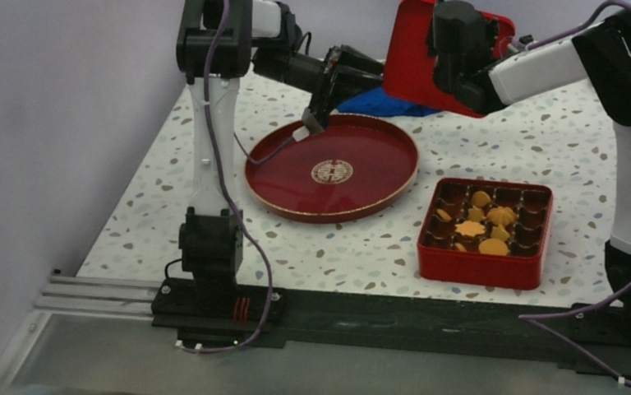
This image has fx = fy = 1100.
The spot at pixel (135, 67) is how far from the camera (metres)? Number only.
2.02
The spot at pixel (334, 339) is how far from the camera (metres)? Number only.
1.56
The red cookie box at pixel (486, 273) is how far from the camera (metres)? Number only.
1.61
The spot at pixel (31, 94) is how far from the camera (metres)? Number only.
1.66
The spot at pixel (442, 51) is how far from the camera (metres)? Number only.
1.52
